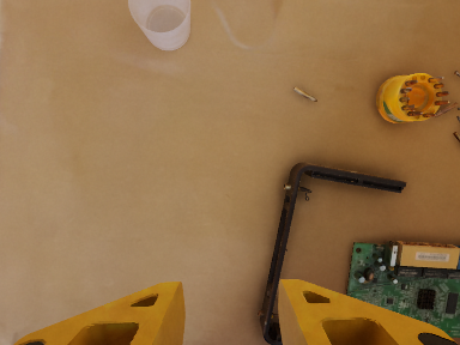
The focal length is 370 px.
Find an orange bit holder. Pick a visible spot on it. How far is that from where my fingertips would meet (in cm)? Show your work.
Where the fingertips would meet: at (229, 295), depth ≈ 9.6 cm
Orange bit holder: at (391, 95), depth ≈ 32.7 cm
Ahead = object depth − fingertip depth = 32.7 − 9.6 = 23.1 cm
Right of the fingertips ≈ 14.3 cm
Down from the fingertips ≈ -10.1 cm
Straight-line distance = √(ahead² + right² + down²) = √(23.1² + 14.3² + (-10.1)²) = 29.0 cm
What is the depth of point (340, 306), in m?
0.077
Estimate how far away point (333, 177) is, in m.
0.334
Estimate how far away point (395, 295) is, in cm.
37.3
